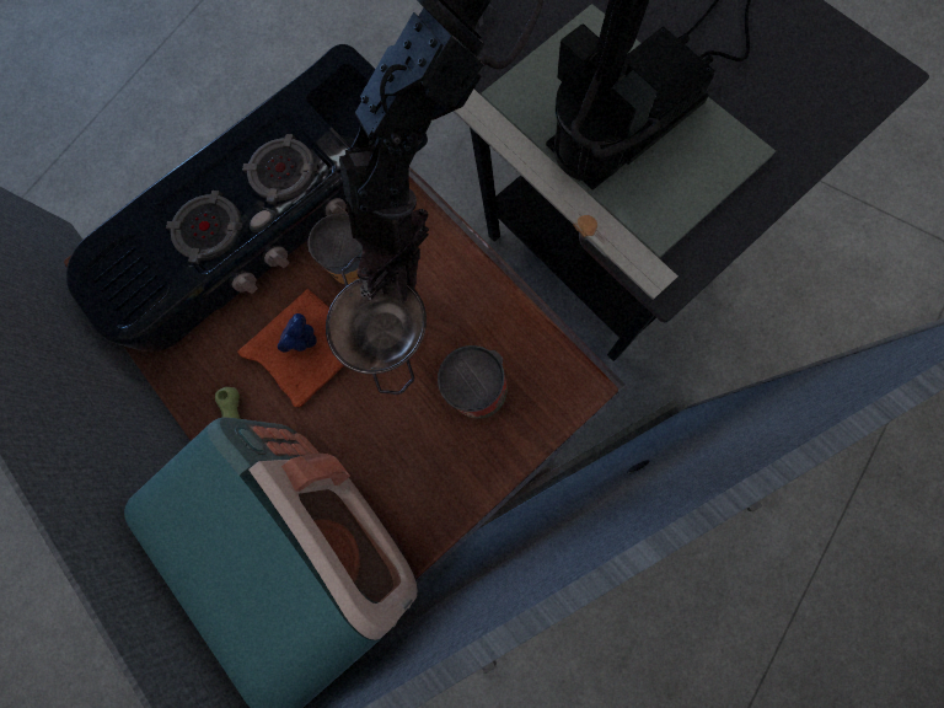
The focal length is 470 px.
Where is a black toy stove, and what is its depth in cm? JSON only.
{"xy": [262, 180], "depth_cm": 55.9}
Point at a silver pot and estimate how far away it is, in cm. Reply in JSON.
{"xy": [379, 323], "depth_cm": 47.6}
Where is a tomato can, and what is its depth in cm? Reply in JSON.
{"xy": [465, 375], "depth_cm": 46.3}
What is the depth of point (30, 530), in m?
1.206
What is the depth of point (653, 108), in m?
0.539
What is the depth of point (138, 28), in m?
1.554
